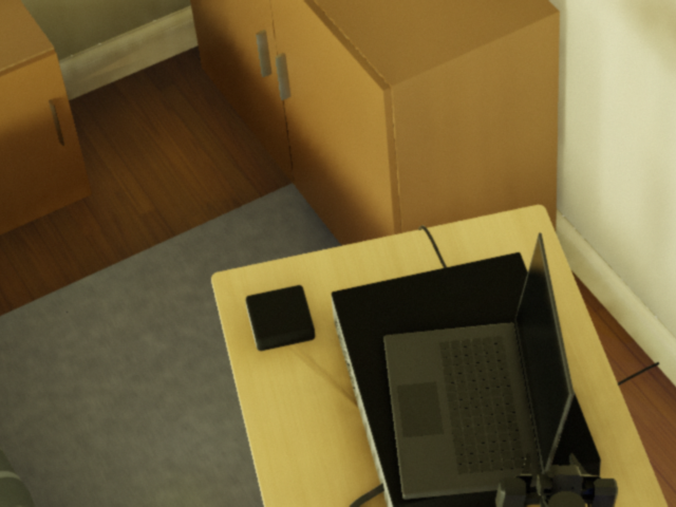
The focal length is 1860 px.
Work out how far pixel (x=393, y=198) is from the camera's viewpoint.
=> 13.8 ft.
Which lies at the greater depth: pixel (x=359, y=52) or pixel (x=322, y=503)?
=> Pixel (x=359, y=52).
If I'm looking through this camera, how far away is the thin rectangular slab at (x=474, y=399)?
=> 10.3 ft.
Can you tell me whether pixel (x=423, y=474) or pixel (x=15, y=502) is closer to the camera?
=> Pixel (x=423, y=474).
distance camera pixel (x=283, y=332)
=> 11.1 ft.
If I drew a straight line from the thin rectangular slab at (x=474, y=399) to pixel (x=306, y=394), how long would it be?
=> 1.1 ft.
